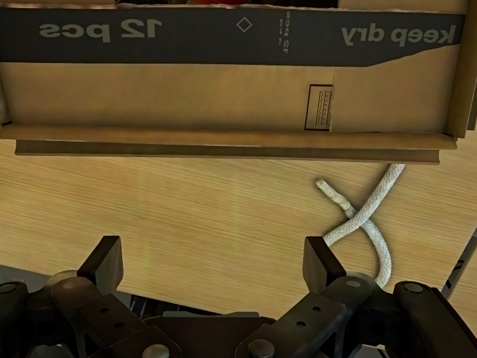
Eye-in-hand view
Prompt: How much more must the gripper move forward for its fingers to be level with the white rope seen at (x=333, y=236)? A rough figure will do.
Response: I'd say 36 cm.

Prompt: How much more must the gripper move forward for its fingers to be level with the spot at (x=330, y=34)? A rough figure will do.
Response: I'd say 11 cm.

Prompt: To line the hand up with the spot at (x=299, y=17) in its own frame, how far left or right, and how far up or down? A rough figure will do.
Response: Aligning the claw with the spot at (x=299, y=17) in the end effector's frame takes 6 cm right and 11 cm up.

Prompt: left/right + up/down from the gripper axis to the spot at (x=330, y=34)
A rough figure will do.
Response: The gripper should go 8 cm right and 10 cm up.

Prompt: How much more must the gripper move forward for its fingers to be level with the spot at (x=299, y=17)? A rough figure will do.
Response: I'd say 11 cm.

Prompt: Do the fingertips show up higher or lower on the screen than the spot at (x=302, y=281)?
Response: In the photo, the fingertips appear higher than the spot at (x=302, y=281).

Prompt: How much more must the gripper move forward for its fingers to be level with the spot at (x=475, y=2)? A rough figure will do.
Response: I'd say 10 cm.

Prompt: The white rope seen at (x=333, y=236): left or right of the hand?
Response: Right!

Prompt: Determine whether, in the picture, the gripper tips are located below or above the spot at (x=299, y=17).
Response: In the picture, the gripper tips are below the spot at (x=299, y=17).

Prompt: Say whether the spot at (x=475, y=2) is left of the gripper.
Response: nope

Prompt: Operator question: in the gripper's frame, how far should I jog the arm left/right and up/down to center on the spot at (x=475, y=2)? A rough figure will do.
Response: The sideways and vertical offset from the gripper's axis to the spot at (x=475, y=2) is 17 cm right and 12 cm up.

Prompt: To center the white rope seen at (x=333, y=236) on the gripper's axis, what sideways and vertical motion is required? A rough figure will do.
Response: You'd move 17 cm right and 16 cm down.

